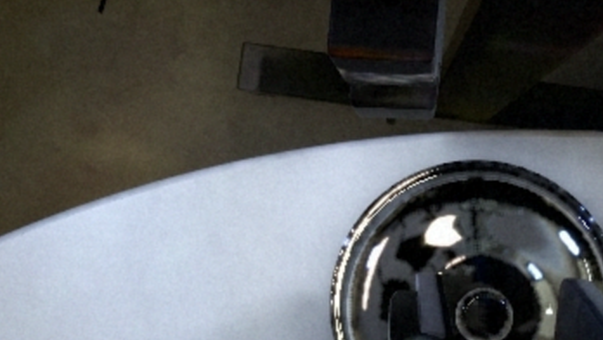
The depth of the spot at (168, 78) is 972 millimetres.
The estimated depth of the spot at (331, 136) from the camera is 935 millimetres.
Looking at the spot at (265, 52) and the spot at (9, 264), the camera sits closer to the spot at (9, 264).
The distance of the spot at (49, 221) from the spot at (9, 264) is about 20 millimetres.
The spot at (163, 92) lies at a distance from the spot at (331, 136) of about 272 millimetres.
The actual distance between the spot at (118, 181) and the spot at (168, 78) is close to 179 millimetres.
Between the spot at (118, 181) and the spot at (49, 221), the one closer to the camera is the spot at (49, 221).
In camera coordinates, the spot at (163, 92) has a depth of 972 millimetres.
